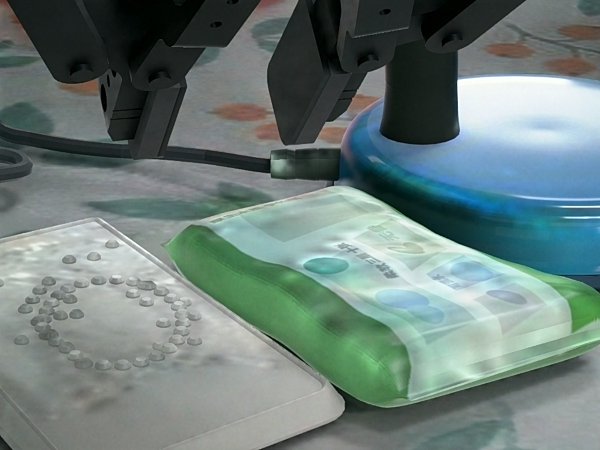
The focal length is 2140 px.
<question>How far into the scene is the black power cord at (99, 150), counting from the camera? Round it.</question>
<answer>~0.77 metres</answer>
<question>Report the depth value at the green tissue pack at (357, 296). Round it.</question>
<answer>~0.61 metres</answer>
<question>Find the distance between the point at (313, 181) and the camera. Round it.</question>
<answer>~0.76 metres</answer>
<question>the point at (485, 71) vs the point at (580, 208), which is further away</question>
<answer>the point at (485, 71)</answer>
